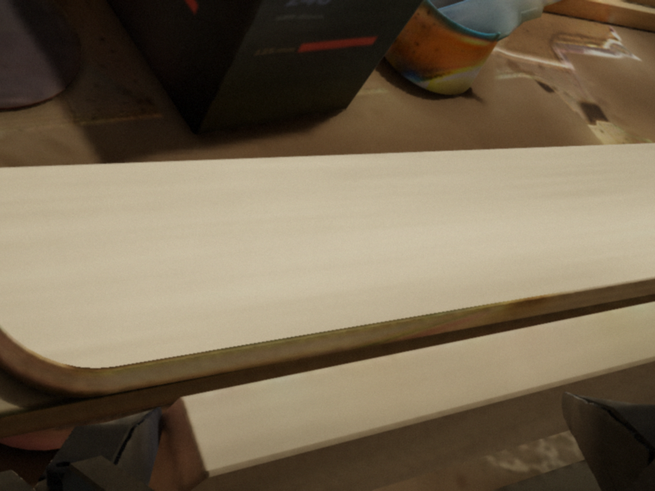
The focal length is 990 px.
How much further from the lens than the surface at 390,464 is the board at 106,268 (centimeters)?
7.2 centimeters.
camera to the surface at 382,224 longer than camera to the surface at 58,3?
No.
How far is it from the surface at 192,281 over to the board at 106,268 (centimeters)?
3.5 centimeters.
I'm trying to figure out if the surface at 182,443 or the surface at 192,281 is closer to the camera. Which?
The surface at 182,443.
